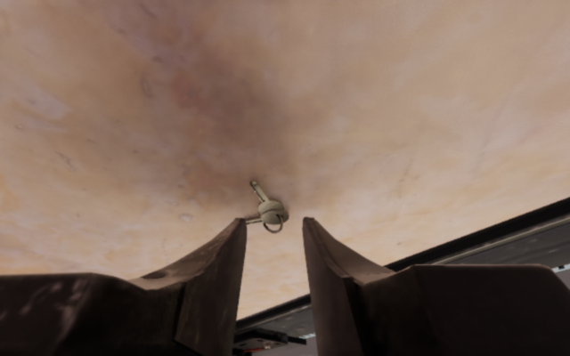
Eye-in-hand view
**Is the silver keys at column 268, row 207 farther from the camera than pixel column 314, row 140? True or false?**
True.

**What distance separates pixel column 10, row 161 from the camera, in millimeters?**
121 mm.

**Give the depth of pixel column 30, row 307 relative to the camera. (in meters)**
0.032 m.

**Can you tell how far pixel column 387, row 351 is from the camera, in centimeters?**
4.3 cm.

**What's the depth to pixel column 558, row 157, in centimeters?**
13.7 cm.

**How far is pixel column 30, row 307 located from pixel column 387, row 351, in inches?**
2.0 in.

